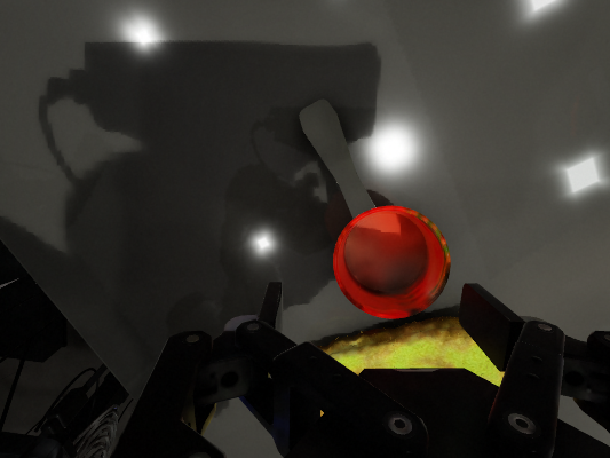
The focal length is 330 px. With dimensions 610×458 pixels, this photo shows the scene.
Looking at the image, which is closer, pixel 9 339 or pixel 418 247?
pixel 418 247

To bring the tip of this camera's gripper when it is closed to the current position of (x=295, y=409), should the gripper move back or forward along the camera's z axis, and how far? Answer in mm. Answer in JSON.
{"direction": "back", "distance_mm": 78}

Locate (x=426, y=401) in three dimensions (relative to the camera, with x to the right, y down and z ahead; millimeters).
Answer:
(31, 44, 82)

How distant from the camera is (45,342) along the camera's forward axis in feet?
3.543

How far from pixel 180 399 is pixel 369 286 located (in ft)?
0.461

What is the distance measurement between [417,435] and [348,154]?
0.134 metres

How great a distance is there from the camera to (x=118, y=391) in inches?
31.10

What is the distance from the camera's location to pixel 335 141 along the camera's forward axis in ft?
0.572

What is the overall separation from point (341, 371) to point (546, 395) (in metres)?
0.048

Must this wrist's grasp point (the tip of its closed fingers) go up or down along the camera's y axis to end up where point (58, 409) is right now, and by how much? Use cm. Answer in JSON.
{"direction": "down", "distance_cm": 19.2}

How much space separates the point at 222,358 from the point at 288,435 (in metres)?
0.030

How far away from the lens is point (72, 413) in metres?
0.428

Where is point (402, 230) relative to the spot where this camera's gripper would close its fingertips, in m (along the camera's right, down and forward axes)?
(0.026, -0.030, 0.028)

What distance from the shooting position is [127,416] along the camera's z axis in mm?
1411

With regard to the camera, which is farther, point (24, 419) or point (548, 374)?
point (24, 419)

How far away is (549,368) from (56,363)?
170.9 centimetres

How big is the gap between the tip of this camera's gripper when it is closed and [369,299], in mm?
13

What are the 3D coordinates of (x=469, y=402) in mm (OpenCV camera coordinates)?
(42, 44, 82)

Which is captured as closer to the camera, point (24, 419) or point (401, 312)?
point (401, 312)

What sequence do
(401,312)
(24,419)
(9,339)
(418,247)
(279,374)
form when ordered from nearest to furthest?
(279,374), (401,312), (418,247), (9,339), (24,419)

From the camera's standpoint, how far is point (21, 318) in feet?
3.422

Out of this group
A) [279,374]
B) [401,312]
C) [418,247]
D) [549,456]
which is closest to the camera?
[549,456]

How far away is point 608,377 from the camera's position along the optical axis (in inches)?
3.98

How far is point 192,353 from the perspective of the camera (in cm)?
9.7

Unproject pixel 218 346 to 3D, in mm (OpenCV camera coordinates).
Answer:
(-28, 39, 109)

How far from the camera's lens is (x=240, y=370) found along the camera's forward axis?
106 millimetres

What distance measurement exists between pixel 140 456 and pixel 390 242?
6.37 inches
